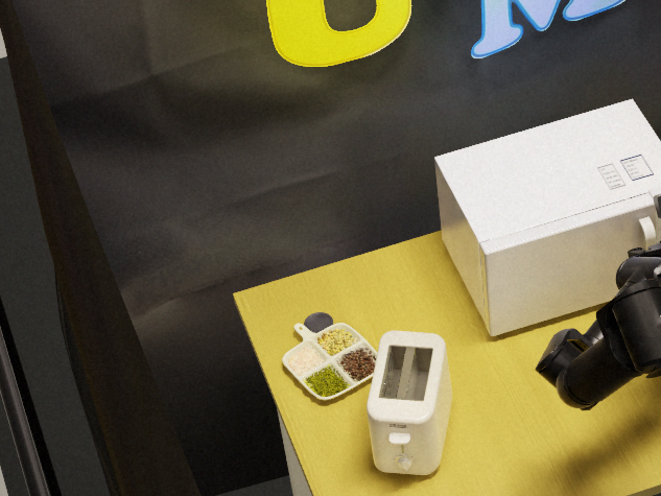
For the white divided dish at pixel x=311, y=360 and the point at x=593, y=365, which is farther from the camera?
The white divided dish at pixel x=311, y=360 sits farther back.

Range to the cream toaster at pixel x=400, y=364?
4.09 m from the camera.

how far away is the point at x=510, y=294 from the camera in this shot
Roughly 4.17 m from the viewpoint.

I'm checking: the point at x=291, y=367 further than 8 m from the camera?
nope

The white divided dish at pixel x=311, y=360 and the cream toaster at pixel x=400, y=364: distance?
My estimate is 0.24 m.

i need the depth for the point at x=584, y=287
4.22 m from the camera.

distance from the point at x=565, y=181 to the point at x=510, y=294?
About 0.25 m apart.

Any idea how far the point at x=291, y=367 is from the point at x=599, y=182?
About 0.70 m.

